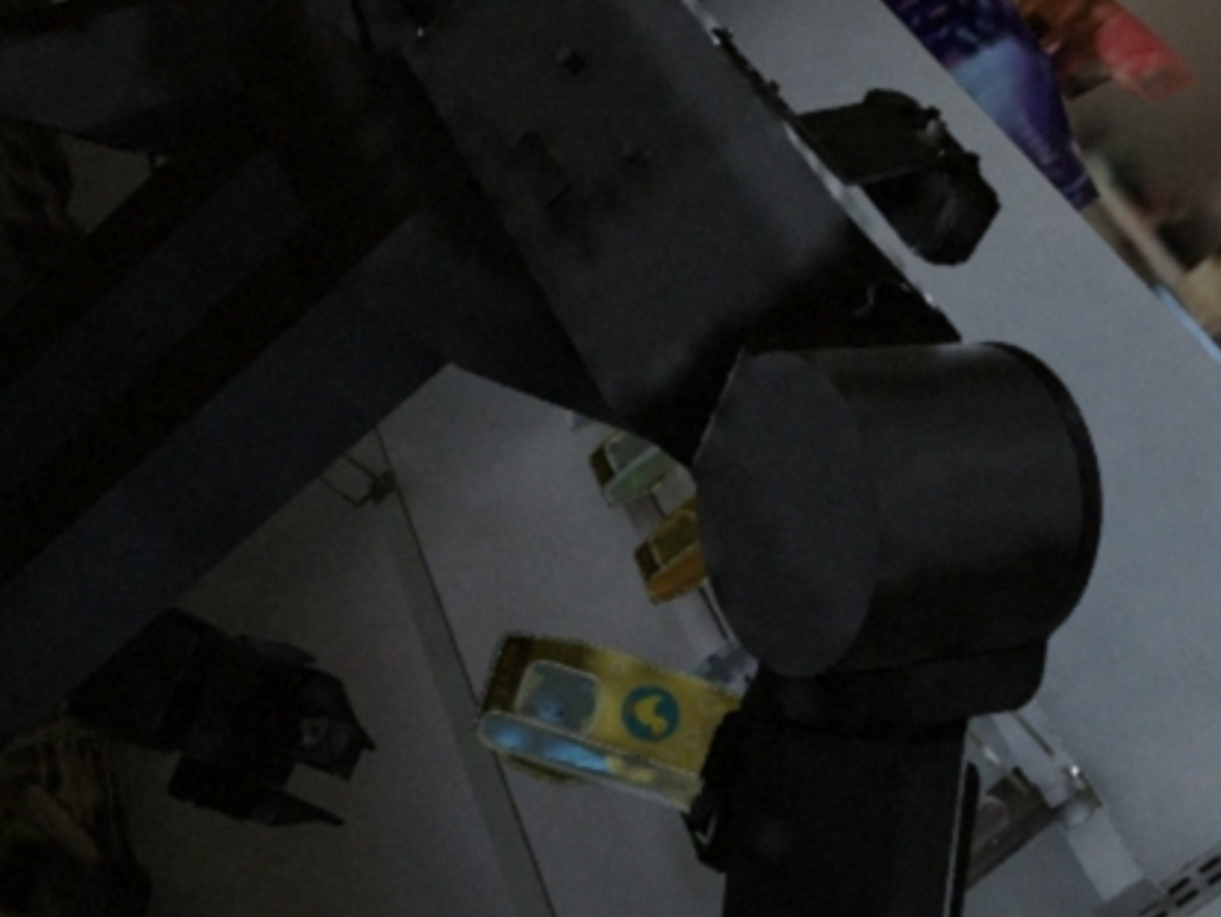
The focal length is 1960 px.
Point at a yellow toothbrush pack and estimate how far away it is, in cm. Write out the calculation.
Location: (544, 712)
Edge pixels: (583, 784), (624, 655)
Size in the image = sqrt((624 - 583)**2 + (784 - 655)**2) = 135 px
Actual size ~ 8.4 cm
Distance from the camera = focal length * actual size / size in the image = 1960 * 8.4 / 135 = 122.0 cm
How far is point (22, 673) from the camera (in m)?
0.831
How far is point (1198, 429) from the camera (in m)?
1.453
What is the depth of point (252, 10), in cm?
96.9
